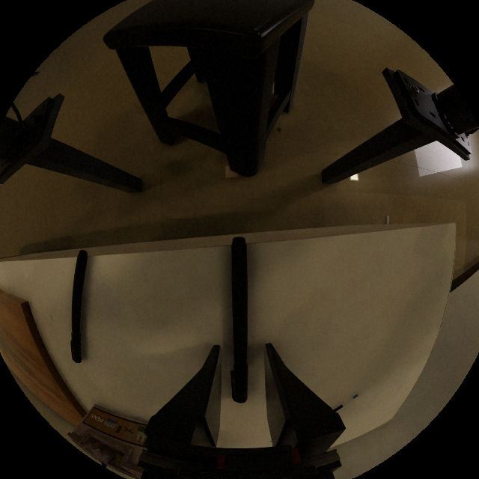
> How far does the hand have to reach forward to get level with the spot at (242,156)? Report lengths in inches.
Counting only the direction the gripper points, the spot at (242,156) is ahead of the jaw tips by 11.9 in.
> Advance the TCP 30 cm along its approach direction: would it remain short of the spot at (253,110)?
No
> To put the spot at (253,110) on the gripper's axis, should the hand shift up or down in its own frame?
In the gripper frame, the vertical direction toward the spot at (253,110) is up.
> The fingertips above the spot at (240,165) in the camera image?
No.
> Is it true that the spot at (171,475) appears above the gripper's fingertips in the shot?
No.
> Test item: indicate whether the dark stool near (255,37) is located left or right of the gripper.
Relative to the end effector, the dark stool near (255,37) falls on the right.
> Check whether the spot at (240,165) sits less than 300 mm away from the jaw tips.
No
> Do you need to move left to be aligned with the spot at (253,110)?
No
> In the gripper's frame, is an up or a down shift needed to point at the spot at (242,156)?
In the tool frame, the vertical direction toward the spot at (242,156) is up.
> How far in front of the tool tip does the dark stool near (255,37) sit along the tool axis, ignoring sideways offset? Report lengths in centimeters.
The approach depth from the fingertips to the dark stool near (255,37) is about 1.0 cm.
